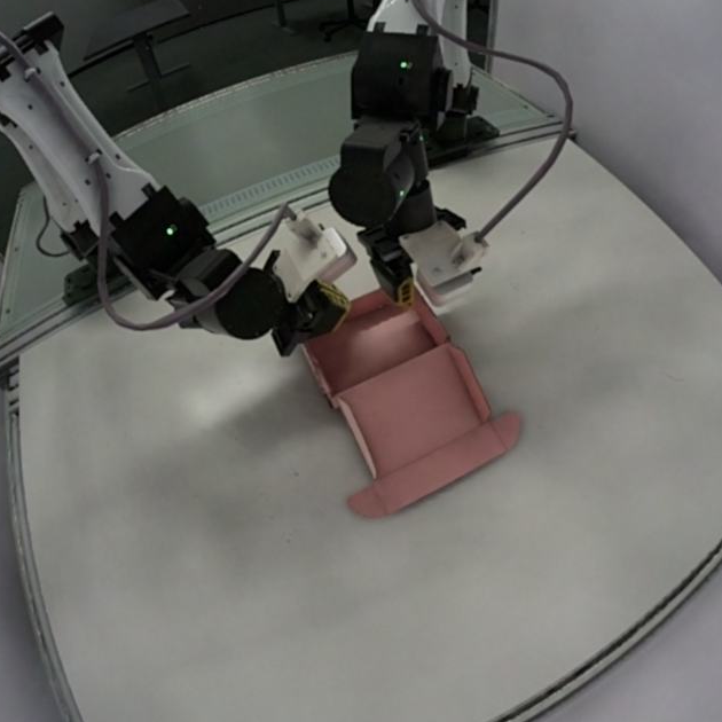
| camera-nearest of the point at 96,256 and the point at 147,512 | The point at 147,512 |
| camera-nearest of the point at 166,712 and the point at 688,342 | The point at 166,712 |
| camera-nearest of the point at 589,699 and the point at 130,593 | The point at 589,699 |
